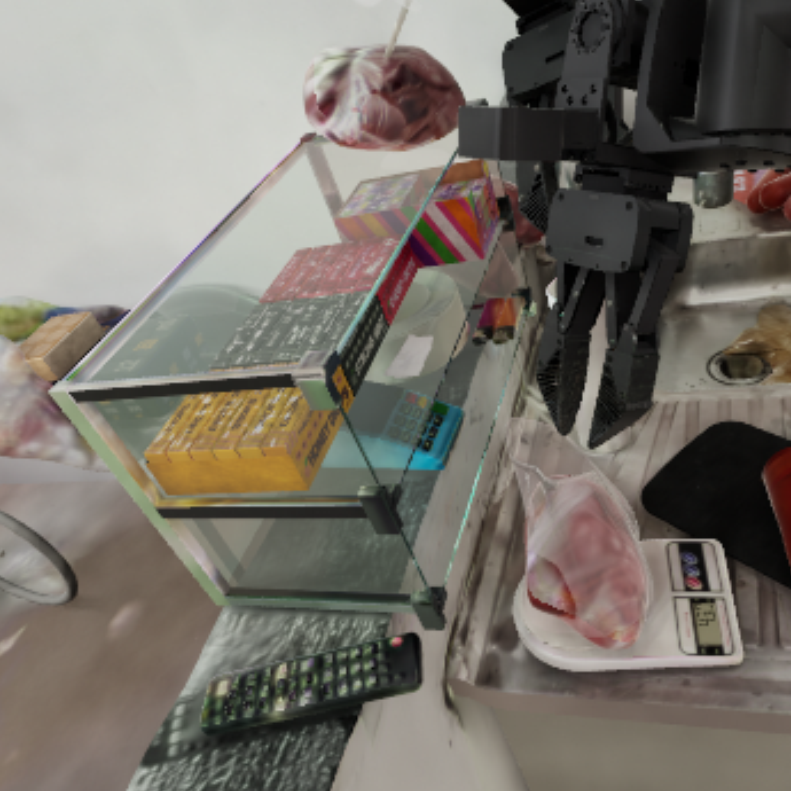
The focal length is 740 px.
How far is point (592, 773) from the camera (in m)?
0.871
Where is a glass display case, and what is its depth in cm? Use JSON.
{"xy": [235, 473], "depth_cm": 50.9}
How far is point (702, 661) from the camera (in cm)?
64.5
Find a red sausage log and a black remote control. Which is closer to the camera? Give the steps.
Red sausage log: pixel (787, 482), depth ≈ 73.2 cm
Black remote control: pixel (326, 679), depth ≈ 53.8 cm
Depths: 53.8 < 73.2
Answer: black remote control
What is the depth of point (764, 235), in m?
1.185
